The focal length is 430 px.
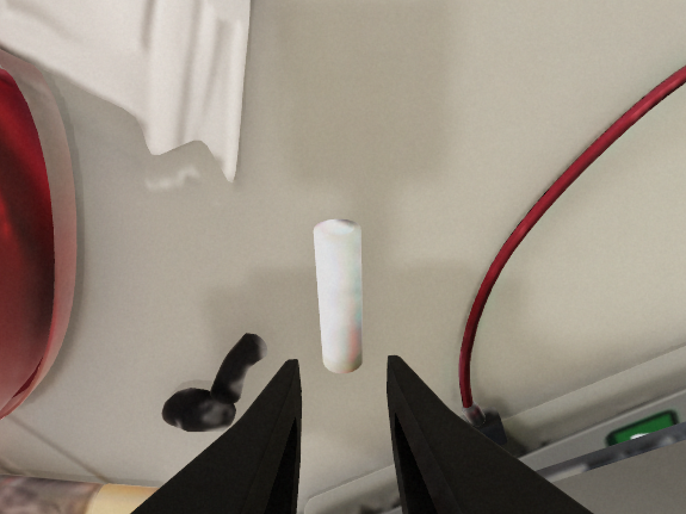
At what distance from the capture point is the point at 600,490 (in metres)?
0.143

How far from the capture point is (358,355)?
0.462ft

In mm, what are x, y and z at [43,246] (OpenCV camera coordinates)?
(-83, -3, 118)

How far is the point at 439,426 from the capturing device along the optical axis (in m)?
0.074

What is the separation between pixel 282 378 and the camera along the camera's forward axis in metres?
0.098

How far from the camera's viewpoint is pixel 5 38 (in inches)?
3.71

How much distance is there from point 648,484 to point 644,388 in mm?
31

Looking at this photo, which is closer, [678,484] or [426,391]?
[426,391]

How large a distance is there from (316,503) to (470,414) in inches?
3.23

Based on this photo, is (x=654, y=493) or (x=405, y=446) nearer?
(x=405, y=446)

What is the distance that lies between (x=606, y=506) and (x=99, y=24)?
20.7 centimetres

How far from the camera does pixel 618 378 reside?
0.157 m

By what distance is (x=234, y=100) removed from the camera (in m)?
0.111

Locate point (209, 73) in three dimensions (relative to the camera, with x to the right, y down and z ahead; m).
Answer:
(-0.033, -0.045, 0.106)

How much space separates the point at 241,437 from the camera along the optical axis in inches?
2.86

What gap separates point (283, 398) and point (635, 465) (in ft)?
0.405

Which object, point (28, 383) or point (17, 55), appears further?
point (28, 383)
